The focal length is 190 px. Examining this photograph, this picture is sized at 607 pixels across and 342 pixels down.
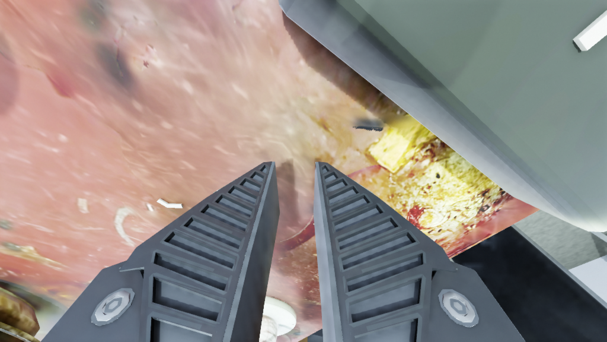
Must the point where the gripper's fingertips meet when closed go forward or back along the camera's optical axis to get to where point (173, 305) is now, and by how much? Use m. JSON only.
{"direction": "back", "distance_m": 0.044}

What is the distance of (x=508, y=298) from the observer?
1.216ft

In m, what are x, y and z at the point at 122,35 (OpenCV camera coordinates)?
(-0.100, -0.075, 0.104)

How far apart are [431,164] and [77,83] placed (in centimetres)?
24.7

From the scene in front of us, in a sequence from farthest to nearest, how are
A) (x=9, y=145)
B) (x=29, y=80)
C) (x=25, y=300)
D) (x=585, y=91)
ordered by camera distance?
(x=25, y=300), (x=9, y=145), (x=29, y=80), (x=585, y=91)

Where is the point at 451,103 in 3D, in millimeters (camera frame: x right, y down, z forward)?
(55, -25, 70)

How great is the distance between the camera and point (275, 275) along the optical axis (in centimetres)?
23.7

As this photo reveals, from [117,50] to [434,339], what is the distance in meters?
0.176

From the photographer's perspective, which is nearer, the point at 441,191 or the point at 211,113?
the point at 211,113

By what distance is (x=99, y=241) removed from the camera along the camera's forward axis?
203 millimetres

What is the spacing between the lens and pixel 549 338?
31.3cm

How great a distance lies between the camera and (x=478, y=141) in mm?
84

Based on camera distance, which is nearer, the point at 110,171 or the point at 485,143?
the point at 485,143

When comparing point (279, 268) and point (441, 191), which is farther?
point (279, 268)

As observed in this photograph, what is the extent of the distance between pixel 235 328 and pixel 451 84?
0.292ft

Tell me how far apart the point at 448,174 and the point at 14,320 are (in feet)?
1.823

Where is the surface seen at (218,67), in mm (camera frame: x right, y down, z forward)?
(-51, -61, 112)

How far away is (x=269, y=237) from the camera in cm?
6.1

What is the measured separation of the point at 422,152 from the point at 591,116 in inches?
2.93

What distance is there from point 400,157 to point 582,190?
81 millimetres

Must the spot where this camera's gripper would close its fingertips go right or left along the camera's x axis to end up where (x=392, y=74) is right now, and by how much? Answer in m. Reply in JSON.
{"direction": "right", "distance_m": 0.039}

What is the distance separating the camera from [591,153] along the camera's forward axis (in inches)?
3.03

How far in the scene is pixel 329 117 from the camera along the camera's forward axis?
5.03 inches

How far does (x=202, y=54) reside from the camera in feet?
0.356

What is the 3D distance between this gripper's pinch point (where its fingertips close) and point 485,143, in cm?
8.6

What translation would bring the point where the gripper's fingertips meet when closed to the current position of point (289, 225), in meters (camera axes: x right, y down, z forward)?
(-0.011, 0.045, 0.108)

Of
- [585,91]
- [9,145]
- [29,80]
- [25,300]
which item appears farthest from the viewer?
[25,300]
